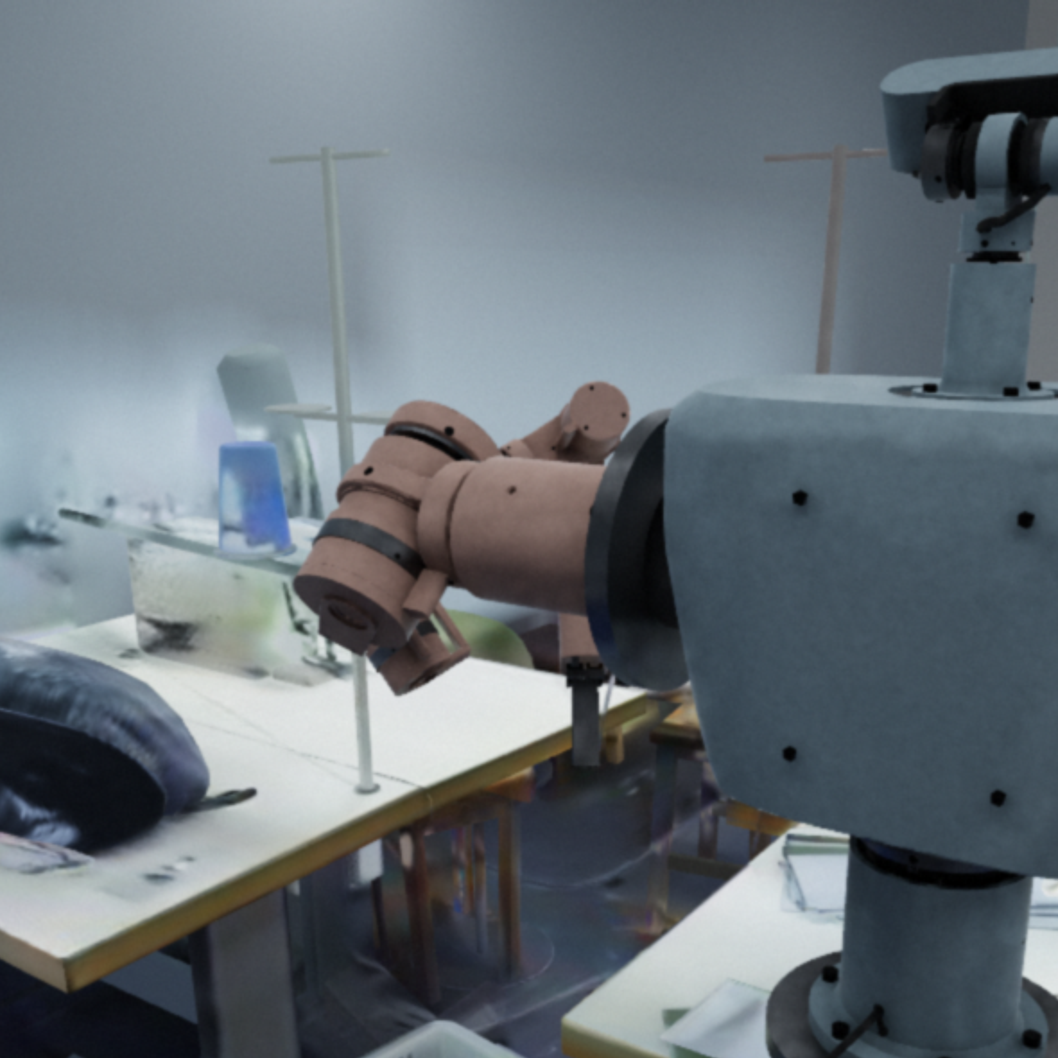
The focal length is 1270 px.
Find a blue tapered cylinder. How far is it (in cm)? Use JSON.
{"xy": [260, 531], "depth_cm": 157.6}
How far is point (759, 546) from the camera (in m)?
0.617
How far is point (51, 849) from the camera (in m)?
1.439
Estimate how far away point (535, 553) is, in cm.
75.3
